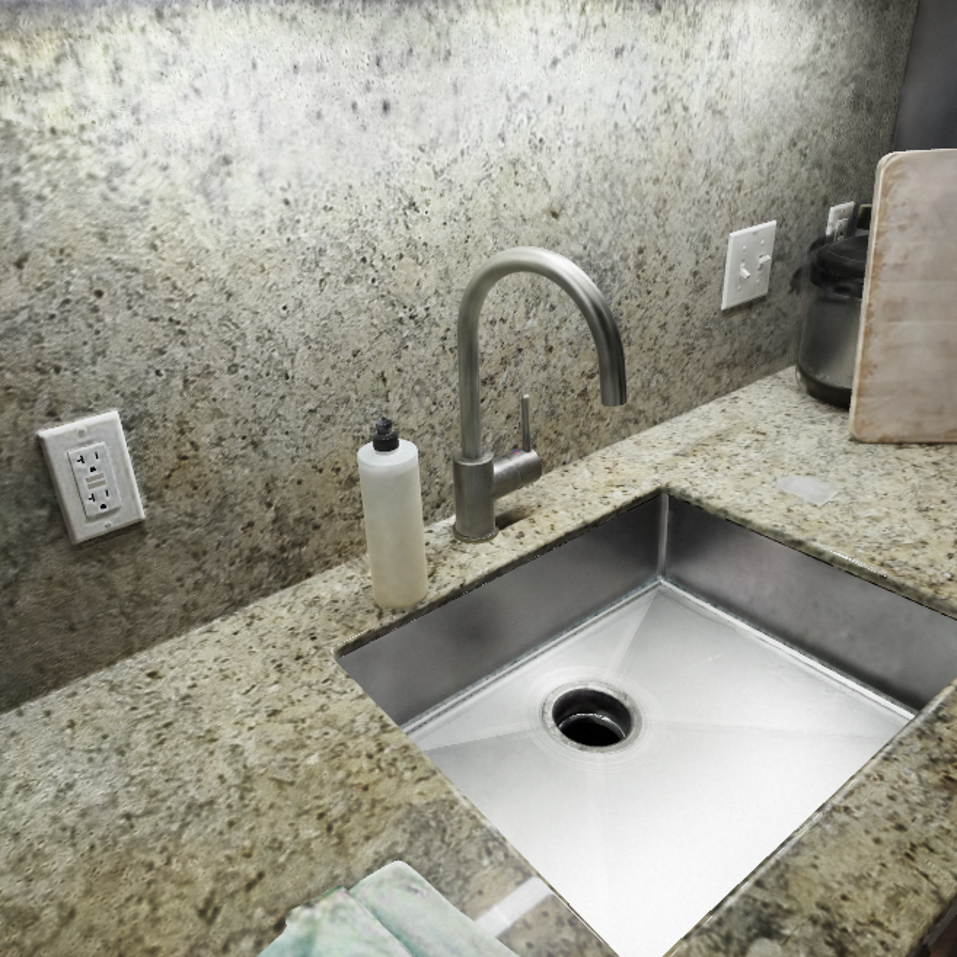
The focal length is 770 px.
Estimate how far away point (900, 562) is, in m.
0.830
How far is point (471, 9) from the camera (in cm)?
76.6
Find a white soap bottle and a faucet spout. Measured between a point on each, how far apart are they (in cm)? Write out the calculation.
White soap bottle: at (389, 503), depth ~ 76.6 cm
Faucet spout: at (555, 268), depth ~ 69.8 cm
Offset across the image ~ 26.5 cm
Depth offset = 76.6 - 69.8 = 6.8 cm
Straight-line distance = sqrt(offset across the image**2 + depth offset**2) = sqrt(26.5**2 + 6.8**2) = 27.4 cm
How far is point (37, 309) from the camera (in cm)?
62.9
